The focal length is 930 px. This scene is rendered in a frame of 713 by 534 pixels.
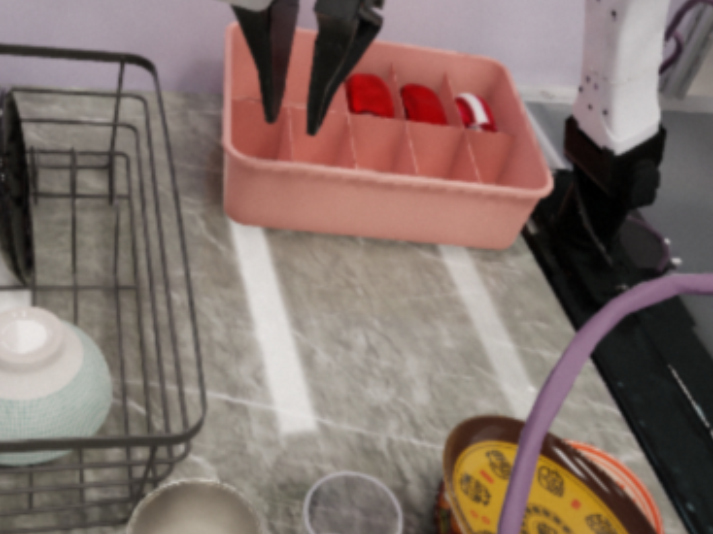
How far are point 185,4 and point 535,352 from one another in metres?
0.516

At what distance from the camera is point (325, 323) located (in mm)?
791

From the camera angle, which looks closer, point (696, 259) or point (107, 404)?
point (107, 404)

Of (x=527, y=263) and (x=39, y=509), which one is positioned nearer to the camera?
(x=39, y=509)

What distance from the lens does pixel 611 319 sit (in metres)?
0.292

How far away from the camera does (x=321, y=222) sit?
0.857 meters

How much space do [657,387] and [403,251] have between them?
261 millimetres

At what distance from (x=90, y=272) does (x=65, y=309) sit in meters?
0.045

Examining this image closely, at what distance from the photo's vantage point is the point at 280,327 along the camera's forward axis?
77.6 cm

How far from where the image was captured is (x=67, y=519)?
615 mm

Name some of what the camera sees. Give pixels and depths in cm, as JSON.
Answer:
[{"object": "black wire dish rack", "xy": [105, 57], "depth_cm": 80.5}]

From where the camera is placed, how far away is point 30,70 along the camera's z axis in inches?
39.21

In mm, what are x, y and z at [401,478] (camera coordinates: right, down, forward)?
(33, 156, 694)

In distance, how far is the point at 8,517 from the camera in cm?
60.7

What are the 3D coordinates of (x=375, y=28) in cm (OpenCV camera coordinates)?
(1.2, -14.1, 54.5)

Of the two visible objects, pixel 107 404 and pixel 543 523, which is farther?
pixel 107 404

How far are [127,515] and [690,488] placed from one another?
0.435m

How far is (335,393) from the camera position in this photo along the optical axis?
73.8 cm
